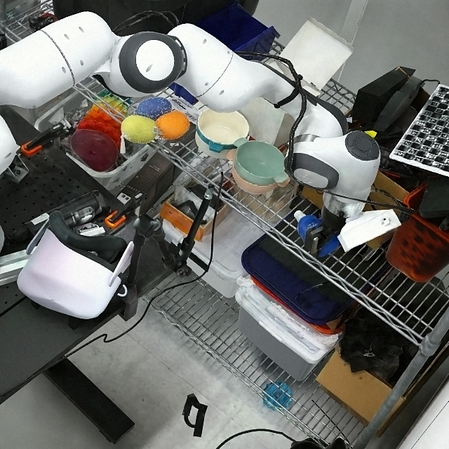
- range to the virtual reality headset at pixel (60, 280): 1.63 metres
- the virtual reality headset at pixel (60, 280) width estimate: 0.19 metres
